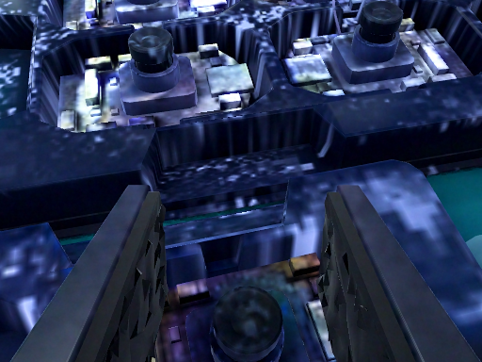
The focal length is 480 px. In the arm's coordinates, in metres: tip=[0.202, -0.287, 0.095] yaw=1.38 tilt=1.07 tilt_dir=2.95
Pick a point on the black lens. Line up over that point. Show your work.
Black lens: pixel (152, 48)
Spot straight below the gripper: (242, 303)
Error right in the image: about -0.028 m
Error up in the image: about 0.076 m
Image right, in the arm's axes = (cos(yaw), sin(yaw)) = (cos(1.38), sin(1.38)) = (0.190, 0.982)
Image up, in the arm's axes = (-sin(yaw), cos(yaw)) = (-0.982, 0.190)
Move = error right * image right + error up * image up = -0.028 * (0.190, 0.982) + 0.076 * (-0.982, 0.190) = (-0.080, -0.013) m
Target = tip + move = (0.202, -0.287) + (-0.080, -0.013) = (0.122, -0.300) m
Length of the move = sqrt((-0.080)^2 + (-0.013)^2) = 0.081 m
Lined up to begin with (within 0.02 m)? 0.081 >= 0.02, so no
